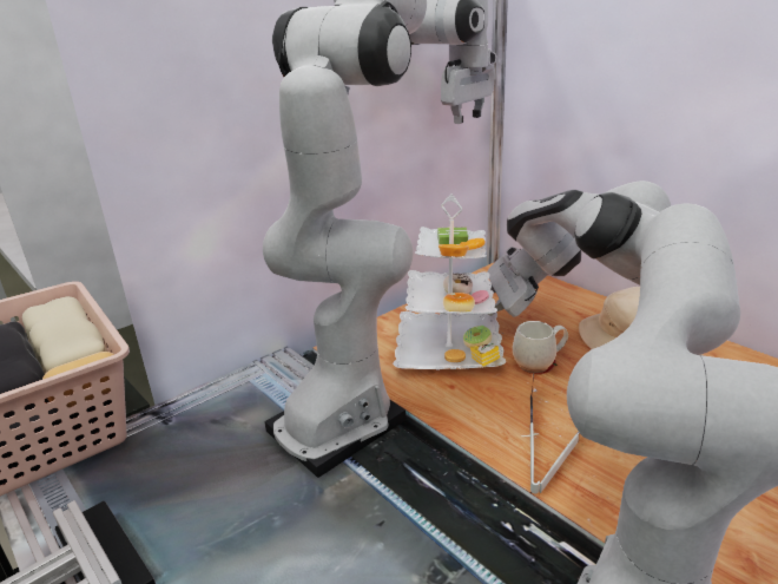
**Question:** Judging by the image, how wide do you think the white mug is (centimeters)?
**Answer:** 9.8 cm

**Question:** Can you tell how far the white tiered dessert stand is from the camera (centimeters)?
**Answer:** 133.2 cm

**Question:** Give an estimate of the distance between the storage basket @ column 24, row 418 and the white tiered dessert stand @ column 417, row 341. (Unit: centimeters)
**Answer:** 74.5 cm

